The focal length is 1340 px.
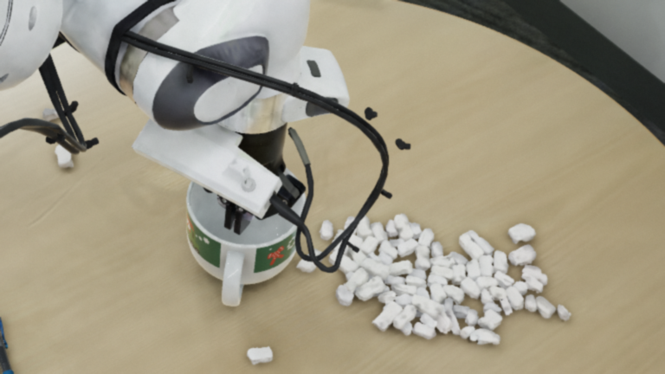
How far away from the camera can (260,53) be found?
42.83 inches

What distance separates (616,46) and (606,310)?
128.8 cm

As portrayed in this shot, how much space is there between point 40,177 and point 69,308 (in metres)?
0.175

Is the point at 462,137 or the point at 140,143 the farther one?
the point at 462,137

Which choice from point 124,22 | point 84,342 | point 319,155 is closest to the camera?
point 124,22

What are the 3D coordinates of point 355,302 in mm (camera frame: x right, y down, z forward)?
(24, 119, 1386)

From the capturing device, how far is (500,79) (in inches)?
63.72

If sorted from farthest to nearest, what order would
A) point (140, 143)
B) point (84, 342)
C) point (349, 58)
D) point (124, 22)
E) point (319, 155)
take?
point (349, 58) > point (319, 155) > point (84, 342) > point (140, 143) > point (124, 22)

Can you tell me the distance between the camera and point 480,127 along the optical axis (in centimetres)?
156.4

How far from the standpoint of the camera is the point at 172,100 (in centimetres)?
105.9

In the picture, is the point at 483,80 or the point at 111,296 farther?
the point at 483,80

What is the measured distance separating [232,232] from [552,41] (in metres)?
1.479

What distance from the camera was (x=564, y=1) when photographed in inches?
105.02

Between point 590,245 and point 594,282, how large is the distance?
5.0cm

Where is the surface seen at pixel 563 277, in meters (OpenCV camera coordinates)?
(0.247, 0.097, 1.437)

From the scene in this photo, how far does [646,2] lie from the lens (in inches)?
98.36

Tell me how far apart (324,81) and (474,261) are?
32.0 centimetres

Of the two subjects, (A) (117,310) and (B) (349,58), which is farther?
(B) (349,58)

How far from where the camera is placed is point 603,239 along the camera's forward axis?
1.477m

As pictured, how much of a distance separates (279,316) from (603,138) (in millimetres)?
466

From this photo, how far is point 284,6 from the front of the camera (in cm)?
108.9

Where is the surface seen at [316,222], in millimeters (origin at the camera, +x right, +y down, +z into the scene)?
(-17, 39, 1447)

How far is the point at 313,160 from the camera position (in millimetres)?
1503
